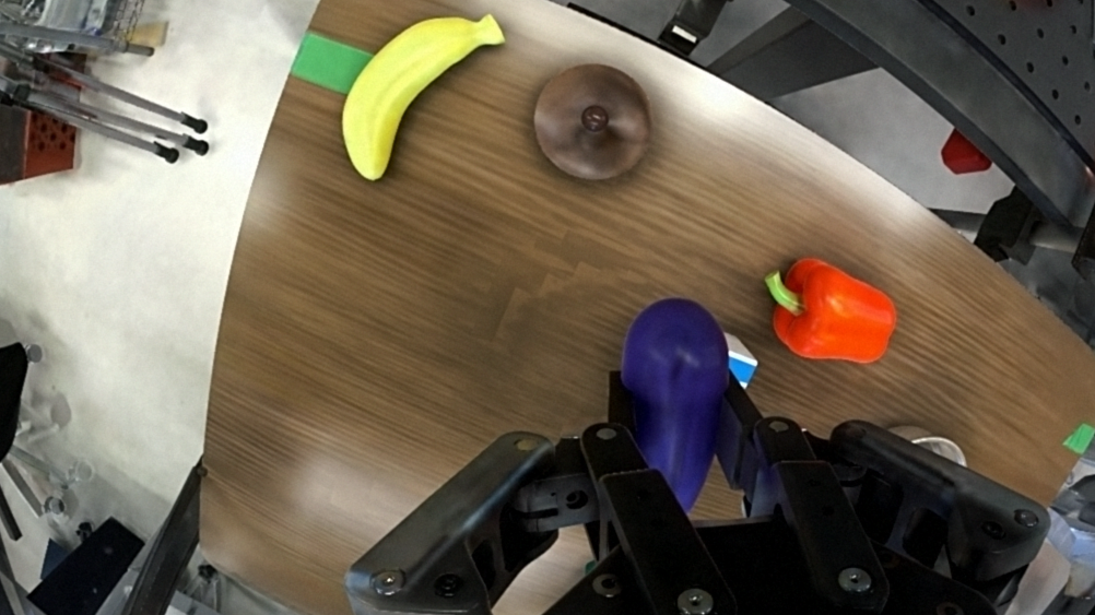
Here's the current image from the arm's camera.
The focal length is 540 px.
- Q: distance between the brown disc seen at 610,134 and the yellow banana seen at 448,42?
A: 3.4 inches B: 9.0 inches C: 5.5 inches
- A: 3.4 inches
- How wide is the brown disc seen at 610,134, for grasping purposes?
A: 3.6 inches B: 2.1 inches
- B: 2.1 inches
